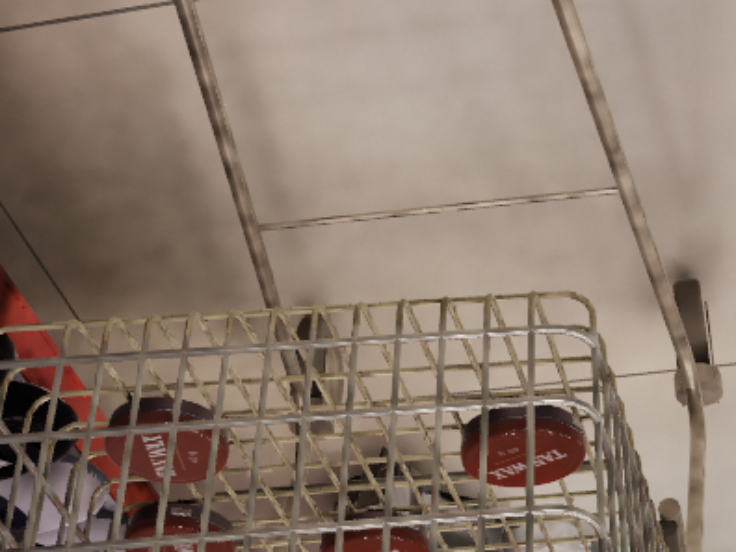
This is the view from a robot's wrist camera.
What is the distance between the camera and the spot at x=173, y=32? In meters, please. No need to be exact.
1.24 meters.
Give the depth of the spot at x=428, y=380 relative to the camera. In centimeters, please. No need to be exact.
163 centimeters.
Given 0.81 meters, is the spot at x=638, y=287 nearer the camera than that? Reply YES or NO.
NO.
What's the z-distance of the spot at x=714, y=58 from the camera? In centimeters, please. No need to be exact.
124 centimeters.
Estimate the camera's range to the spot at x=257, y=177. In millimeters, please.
1379 millimeters.
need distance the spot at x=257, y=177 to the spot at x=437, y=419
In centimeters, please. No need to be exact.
75 centimeters.
